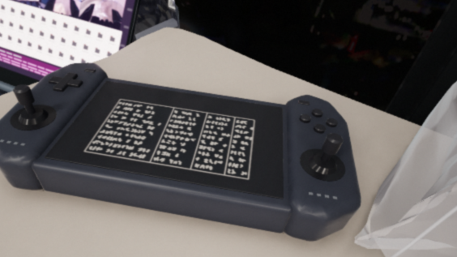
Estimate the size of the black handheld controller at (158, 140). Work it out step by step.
Real size ≈ 20.5 cm
Edge pixels: (6, 113), (357, 176)
Apparent size = √((357 - 6)² + (176 - 113)²) = 357 px
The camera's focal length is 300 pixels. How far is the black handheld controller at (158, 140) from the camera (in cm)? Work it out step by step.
Depth = focal length · real size / apparent size = 300 · 20.5 / 357 = 17.2 cm
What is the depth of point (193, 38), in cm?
33.4
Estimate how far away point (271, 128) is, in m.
0.188
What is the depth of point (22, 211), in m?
0.163
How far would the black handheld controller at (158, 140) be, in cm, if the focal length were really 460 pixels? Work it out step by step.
Depth = focal length · real size / apparent size = 460 · 20.5 / 357 = 26.4 cm
